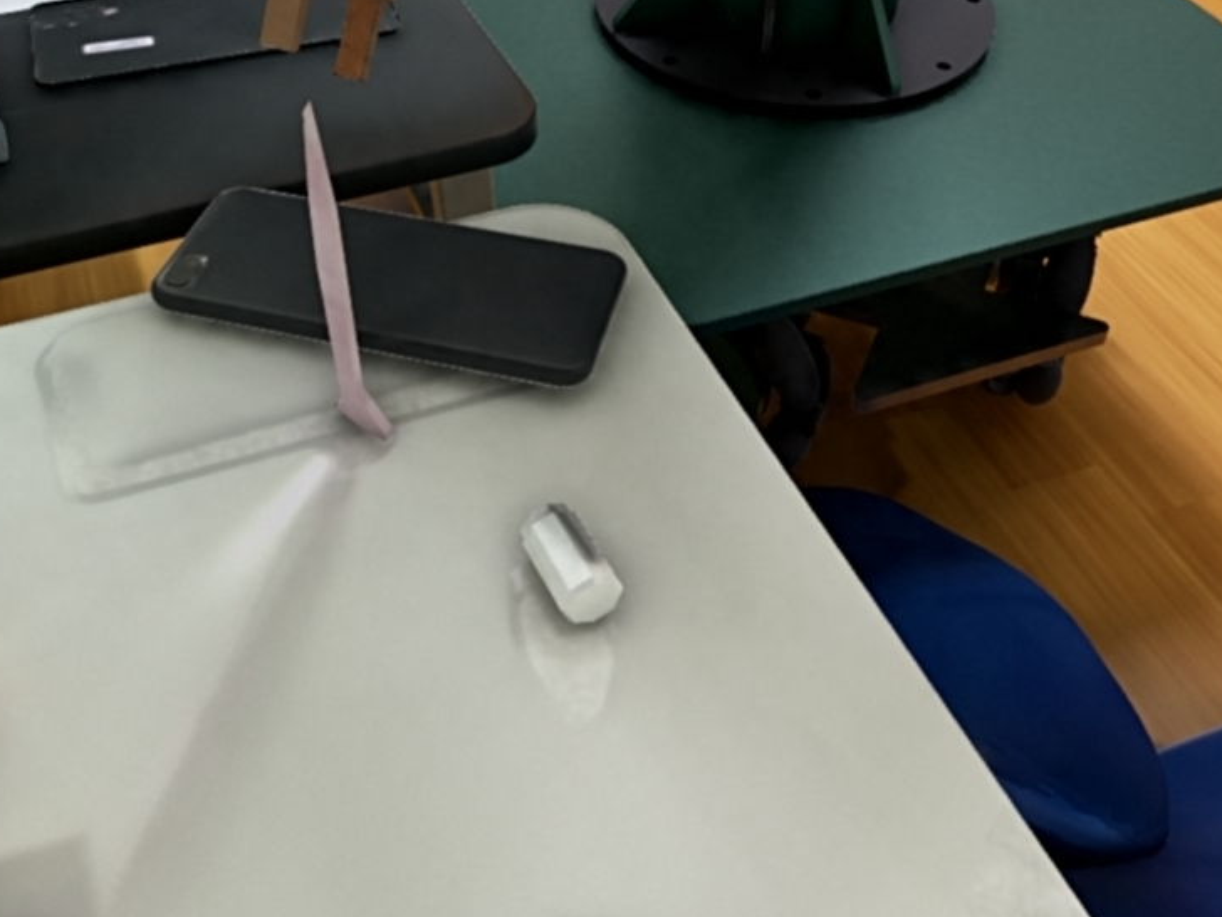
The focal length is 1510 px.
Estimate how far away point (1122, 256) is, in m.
1.165
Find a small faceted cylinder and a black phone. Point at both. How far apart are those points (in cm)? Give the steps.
Small faceted cylinder: pixel (584, 570), depth ≈ 45.8 cm
Black phone: pixel (559, 303), depth ≈ 56.6 cm
Gap in the image plane ≈ 7.8 cm
Depth gap = 56.6 - 45.8 = 10.8 cm
Distance = sqrt(gap in the image plane^2 + depth gap^2) = sqrt(7.8^2 + 10.8^2) = 13.3 cm
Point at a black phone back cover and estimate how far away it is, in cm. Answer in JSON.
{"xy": [81, 56], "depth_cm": 73.2}
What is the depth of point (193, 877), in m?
0.402
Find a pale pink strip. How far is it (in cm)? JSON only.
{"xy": [326, 224], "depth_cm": 47.7}
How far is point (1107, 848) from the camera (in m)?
0.688
